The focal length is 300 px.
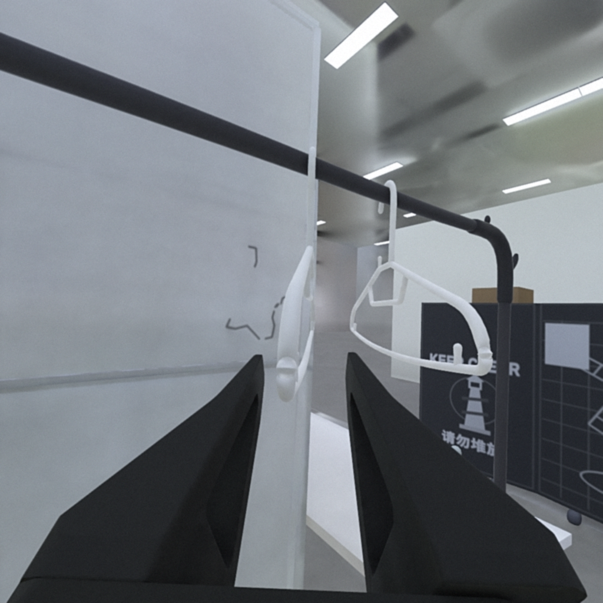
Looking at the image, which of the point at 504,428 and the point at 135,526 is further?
the point at 504,428

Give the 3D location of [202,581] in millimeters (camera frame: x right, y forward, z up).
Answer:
(-21, 62, -58)

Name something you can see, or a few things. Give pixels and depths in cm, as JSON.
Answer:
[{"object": "white hanger", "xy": [290, 374], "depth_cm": 10.4}, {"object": "black clothes rack", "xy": [205, 125], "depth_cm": 22.8}]

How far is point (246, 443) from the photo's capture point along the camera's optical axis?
0.334 ft

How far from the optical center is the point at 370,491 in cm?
9.1

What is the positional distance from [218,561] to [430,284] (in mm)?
221

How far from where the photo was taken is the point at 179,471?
5.8cm

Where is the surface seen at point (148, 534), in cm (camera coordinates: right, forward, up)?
(-2.3, 4.6, -3.5)

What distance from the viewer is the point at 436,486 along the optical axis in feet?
0.171

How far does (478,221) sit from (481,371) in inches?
15.17

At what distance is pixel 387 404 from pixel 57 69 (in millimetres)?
254

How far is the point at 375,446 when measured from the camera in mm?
72

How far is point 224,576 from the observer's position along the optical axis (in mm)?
78

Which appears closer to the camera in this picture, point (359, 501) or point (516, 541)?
point (516, 541)

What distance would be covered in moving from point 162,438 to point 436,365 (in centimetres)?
20.5

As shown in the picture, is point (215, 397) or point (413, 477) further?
point (215, 397)

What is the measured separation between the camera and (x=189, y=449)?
64 millimetres

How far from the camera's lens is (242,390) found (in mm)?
89
